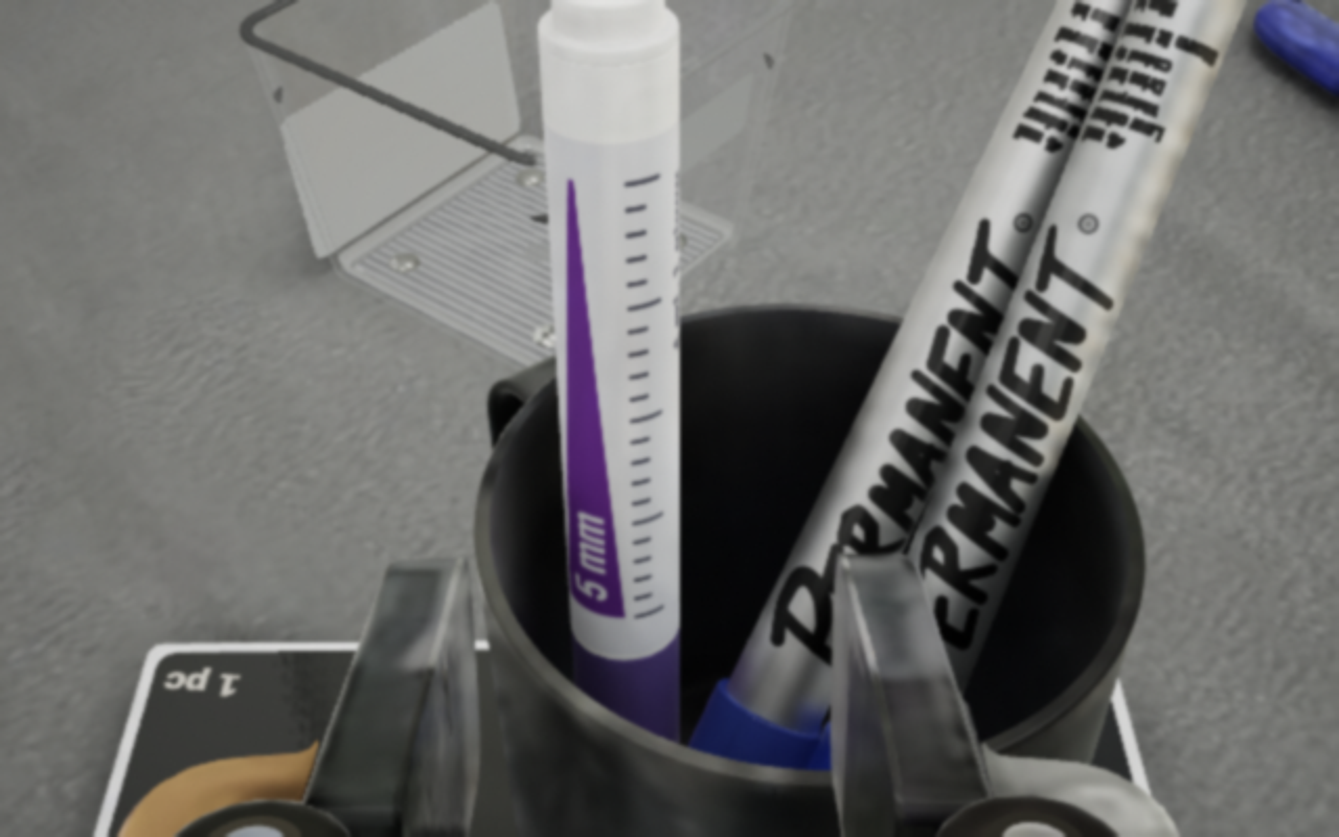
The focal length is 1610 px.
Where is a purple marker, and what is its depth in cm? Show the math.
Location: (607, 327)
Edges: (554, 329), (679, 329)
Apparent size = 679 - 554 = 125 px
Actual size ≈ 1.5 cm
Distance = focal length · actual size / apparent size = 1610 · 1.5 / 125 = 19.3 cm
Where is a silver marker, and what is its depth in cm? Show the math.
Location: (996, 476)
Edges: (1008, 308), (1104, 347)
Apparent size = √((1104 - 1008)² + (347 - 308)²) = 104 px
Actual size ≈ 1.3 cm
Distance = focal length · actual size / apparent size = 1610 · 1.3 / 104 = 20.1 cm
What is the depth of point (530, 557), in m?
0.223
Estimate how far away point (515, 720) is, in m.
0.197
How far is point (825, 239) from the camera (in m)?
0.449
